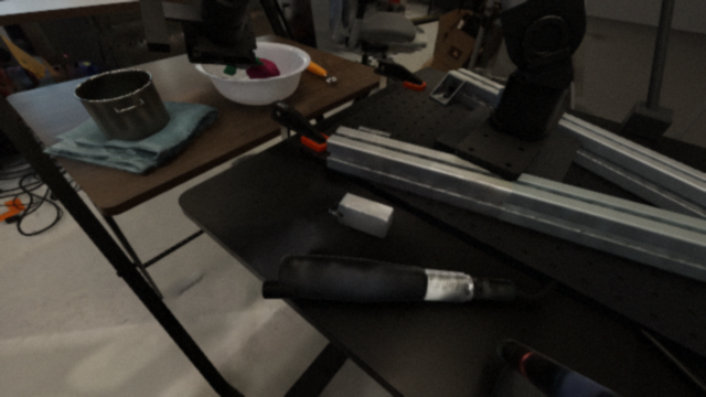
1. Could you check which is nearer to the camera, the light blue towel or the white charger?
white charger
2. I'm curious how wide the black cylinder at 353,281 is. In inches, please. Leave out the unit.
1.2
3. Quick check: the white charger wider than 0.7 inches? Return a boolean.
true
